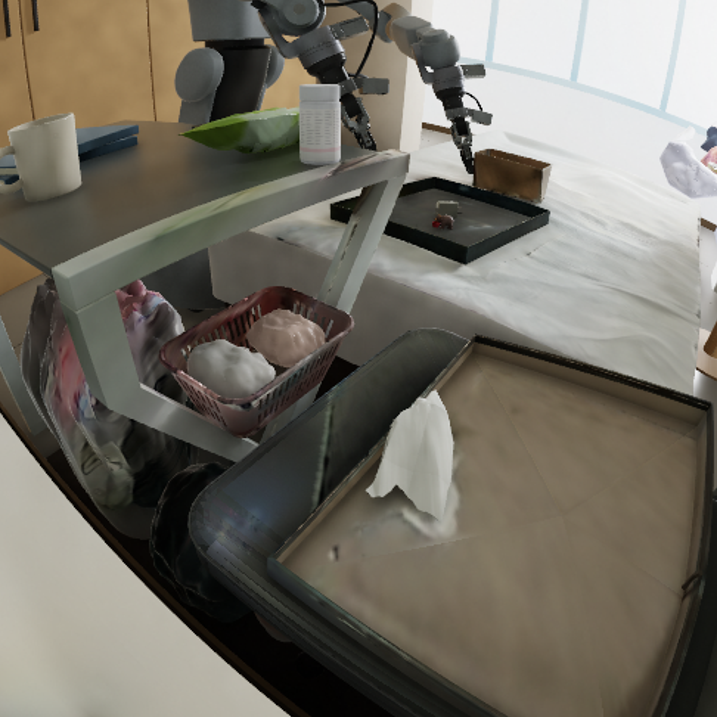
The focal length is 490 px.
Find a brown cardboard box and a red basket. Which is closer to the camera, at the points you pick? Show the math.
Brown cardboard box: at (527, 179), depth ≈ 105.9 cm
Red basket: at (230, 419), depth ≈ 47.9 cm
Comparison: 47.9 < 105.9
Closer to the camera: red basket
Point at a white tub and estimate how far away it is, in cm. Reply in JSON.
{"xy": [319, 133], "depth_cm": 47.1}
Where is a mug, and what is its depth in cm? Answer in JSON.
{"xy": [34, 140], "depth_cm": 39.2}
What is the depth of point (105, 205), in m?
0.412
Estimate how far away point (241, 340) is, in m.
0.580
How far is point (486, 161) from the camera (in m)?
1.094
